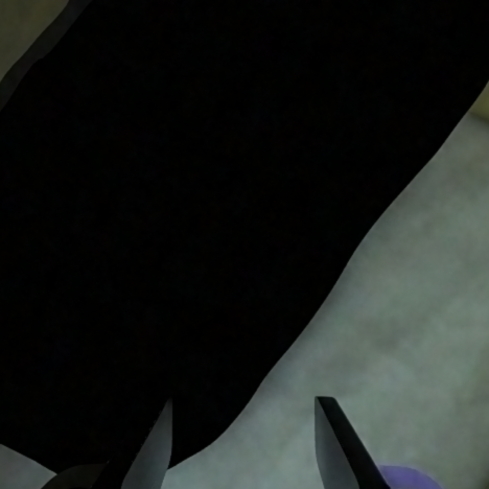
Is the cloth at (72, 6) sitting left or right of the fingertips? The cloth at (72, 6)? left.
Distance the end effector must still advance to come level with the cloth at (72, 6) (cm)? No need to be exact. The cloth at (72, 6) is 6 cm ahead.
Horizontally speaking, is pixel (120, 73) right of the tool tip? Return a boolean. False
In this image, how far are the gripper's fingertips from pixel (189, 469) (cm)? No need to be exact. The gap is 14 cm.
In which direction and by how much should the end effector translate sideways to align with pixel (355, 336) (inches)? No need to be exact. Just about 3 in right.
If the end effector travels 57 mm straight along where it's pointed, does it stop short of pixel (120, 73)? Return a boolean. False
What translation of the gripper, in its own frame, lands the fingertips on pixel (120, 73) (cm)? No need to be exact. The gripper should go 7 cm left, 16 cm up and 4 cm forward.
